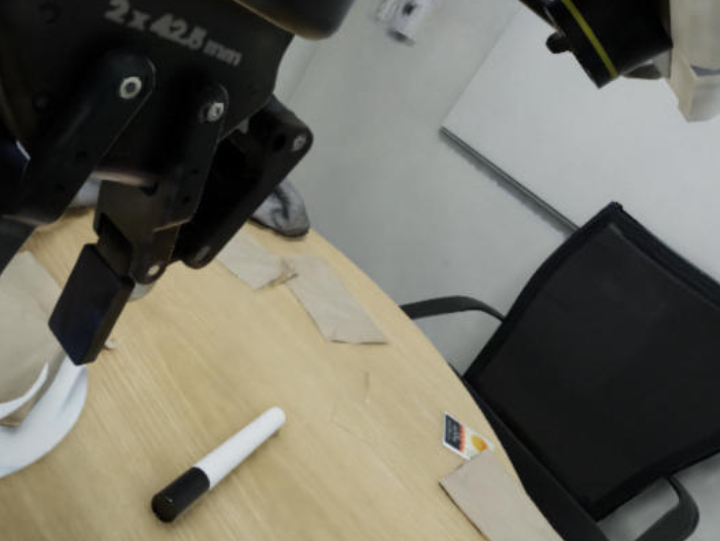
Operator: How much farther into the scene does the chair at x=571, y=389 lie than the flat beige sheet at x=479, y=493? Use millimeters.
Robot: 706
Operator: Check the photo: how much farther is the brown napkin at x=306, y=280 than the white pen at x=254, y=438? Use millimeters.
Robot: 289
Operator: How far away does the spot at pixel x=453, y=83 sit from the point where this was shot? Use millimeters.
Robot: 1702
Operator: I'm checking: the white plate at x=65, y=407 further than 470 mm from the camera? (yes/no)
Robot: No
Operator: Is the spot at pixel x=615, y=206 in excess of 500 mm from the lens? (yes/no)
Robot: Yes
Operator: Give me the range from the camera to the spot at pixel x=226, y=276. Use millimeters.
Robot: 581
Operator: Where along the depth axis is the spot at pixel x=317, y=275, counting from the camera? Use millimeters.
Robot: 709
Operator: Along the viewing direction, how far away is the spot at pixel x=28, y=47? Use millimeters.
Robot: 94
